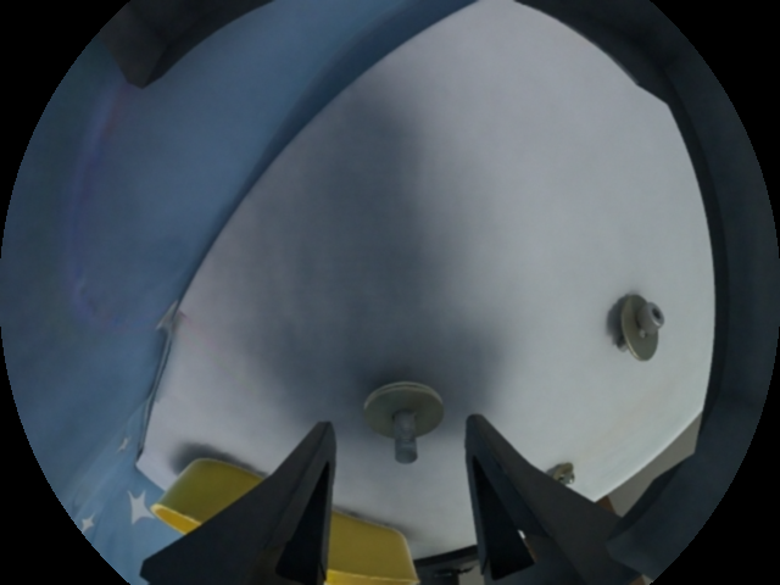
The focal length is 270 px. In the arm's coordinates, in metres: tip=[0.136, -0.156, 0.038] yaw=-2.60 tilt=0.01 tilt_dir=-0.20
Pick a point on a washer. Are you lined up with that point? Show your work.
Washer: pixel (430, 413)
Going straight down, the gripper lands at: (399, 399)
Error right in the image ≈ 0.013 m
Error up in the image ≈ -0.001 m
Image right, in the arm's axes = (cos(yaw), sin(yaw)) = (cos(-2.60), sin(-2.60)) = (-0.857, -0.516)
Image up, in the arm's axes = (-sin(yaw), cos(yaw)) = (0.516, -0.857)
Move = error right × image right + error up × image up = 0.013 × (-0.857, -0.516) + (-0.001) × (0.516, -0.857) = (-0.012, -0.006) m
Goal = tip + move = (0.136, -0.156) + (-0.012, -0.006) = (0.124, -0.162) m
Distance to move = √((-0.012)² + (-0.006)²) = 0.013 m
Lined up (within 0.02 m)? 0.013 < 0.02, so yes
